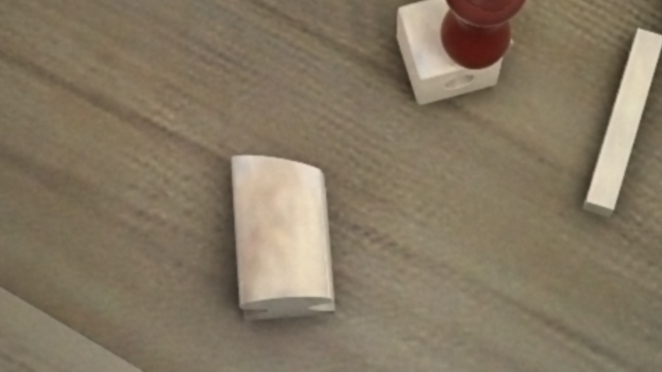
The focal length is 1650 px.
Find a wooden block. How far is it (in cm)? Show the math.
Pixel: (282, 244)
Endpoints: (276, 158), (288, 317)
Apparent size = sqrt((288 - 276)**2 + (317 - 158)**2) = 159 px
True size ~ 5.6 cm
Depth = focal length * true size / apparent size = 1650 * 5.6 / 159 = 58.1 cm
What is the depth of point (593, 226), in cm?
58.3
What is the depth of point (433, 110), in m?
0.601
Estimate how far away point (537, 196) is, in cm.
58.8
